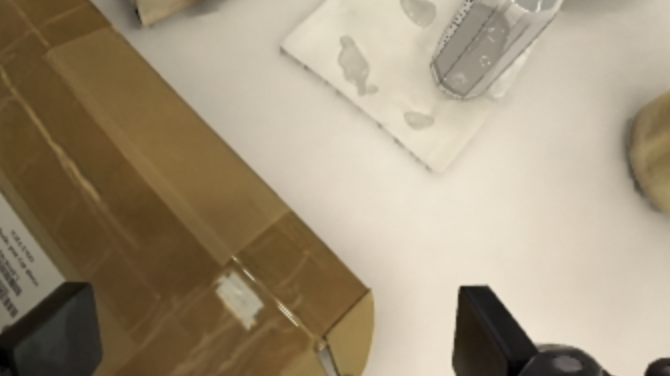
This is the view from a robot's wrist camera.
Prompt: Determine whether the gripper is lined up with the spot at (277, 323) to a tolerance of 3.2 centimetres.
1: Yes 2: No
Response: 2: No

Prompt: Determine whether the gripper is lined up with the white napkin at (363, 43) to a tolerance of 5 centimetres.
1: No 2: Yes
Response: 1: No

Prompt: How far forward must the end effector still travel before its fingertips come level with the white napkin?
1: 21 centimetres 2: 36 centimetres
Response: 1: 21 centimetres

Prompt: How far is it, along the gripper's heading, from the fingertips to the spot at (277, 323)?
1: 3 centimetres 2: 8 centimetres 3: 2 centimetres 4: 5 centimetres
Response: 2: 8 centimetres

